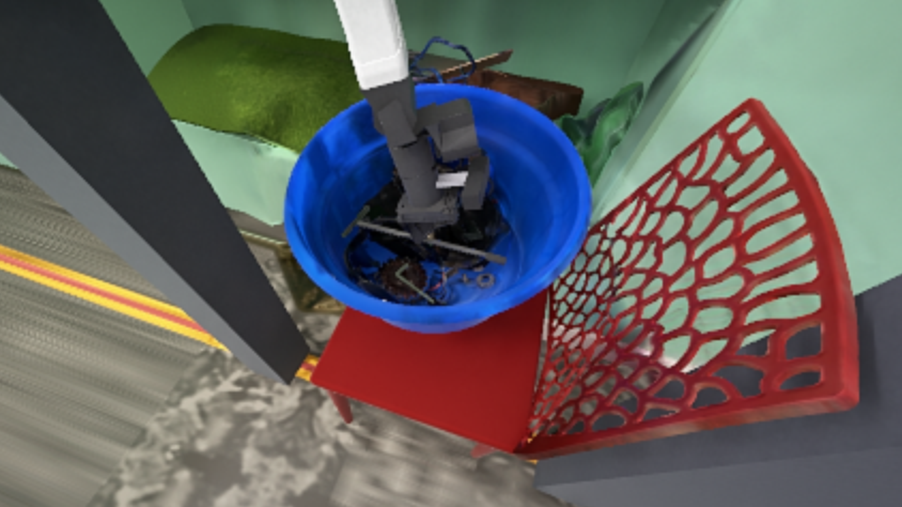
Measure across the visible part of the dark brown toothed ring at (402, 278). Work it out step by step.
Actual span ≈ 10.6 cm
Edge pixels: (378, 278), (426, 278)
Span in pixels = 426 - 378 = 48 px
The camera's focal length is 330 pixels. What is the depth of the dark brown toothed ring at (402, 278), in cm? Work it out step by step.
Distance from the camera = focal length · actual span / span in pixels = 330 · 10.6 / 48 = 72.9 cm
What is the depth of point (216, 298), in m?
0.647
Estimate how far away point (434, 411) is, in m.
0.623
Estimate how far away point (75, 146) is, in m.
0.369
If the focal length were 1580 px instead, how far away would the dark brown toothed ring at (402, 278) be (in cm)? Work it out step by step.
Distance from the camera = focal length · actual span / span in pixels = 1580 · 10.6 / 48 = 348.9 cm
